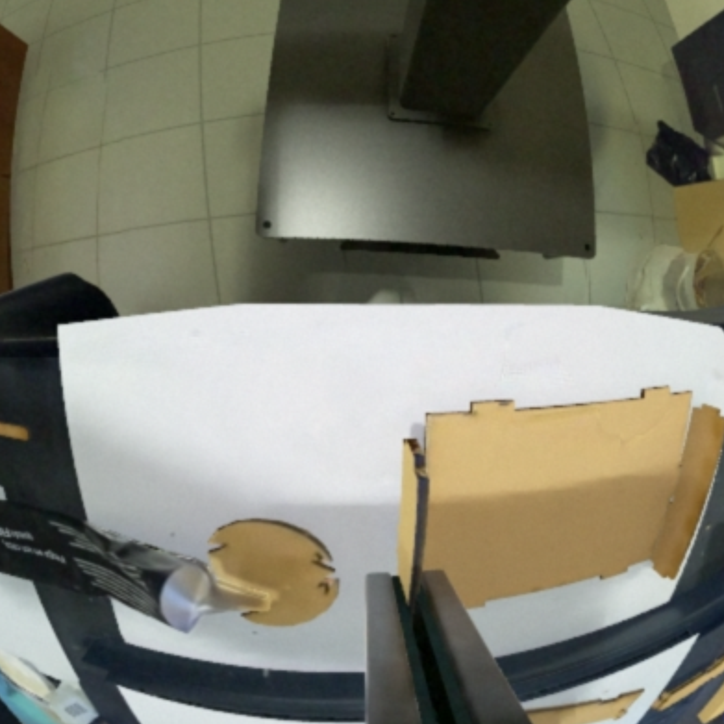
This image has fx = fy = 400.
The black glue tube at (74, 560) lies at a distance from the spot at (702, 450) of about 27.5 cm.
The round tan wooden disc at (295, 550) lies at a distance from the tan wooden panel at (602, 473) of about 11.9 cm.
Between the spot at (293, 658) and the spot at (495, 499), the distance is 11.7 cm.
A straight line from the spot at (517, 623) to the spot at (493, 400) would be 11.3 cm long.
The z-distance from the camera to the black glue tube at (74, 560) is 13.1 cm.
The range from the camera to the round tan wooden disc at (295, 550) is 13.3 cm.
Seen from the camera, the tan wooden panel at (602, 473) lies at a depth of 13.2 cm.
From the look of it, the spot at (517, 623) is 14.7 cm from the camera.
